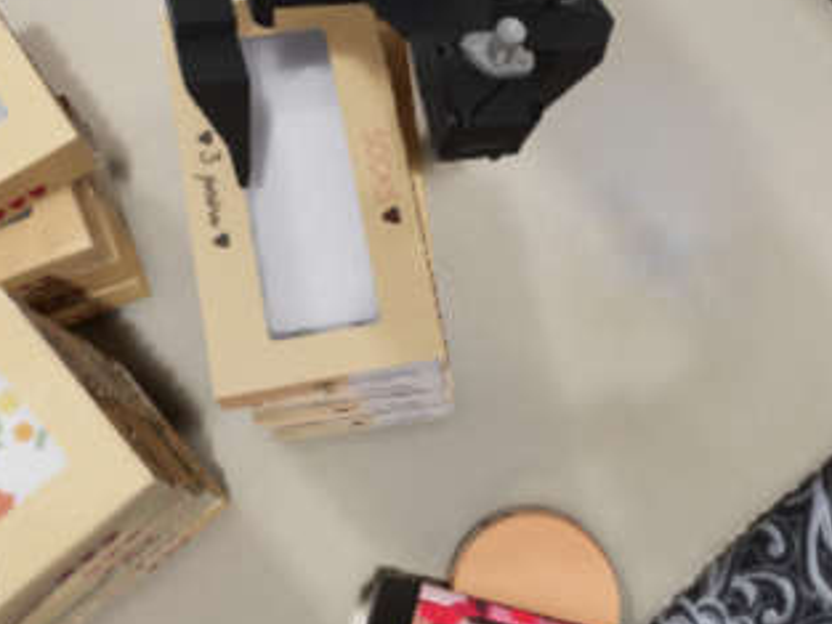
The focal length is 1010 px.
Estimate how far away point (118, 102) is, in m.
0.592
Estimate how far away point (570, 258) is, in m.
0.582
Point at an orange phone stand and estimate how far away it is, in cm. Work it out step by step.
Location: (586, 580)
Endpoints: (467, 543), (618, 583)
Apparent size = sqrt((618 - 467)^2 + (583 - 543)^2) = 156 px
True size: about 8.1 cm
Distance from the camera = focal length * true size / apparent size = 1010 * 8.1 / 156 = 52.4 cm
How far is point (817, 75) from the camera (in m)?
0.623
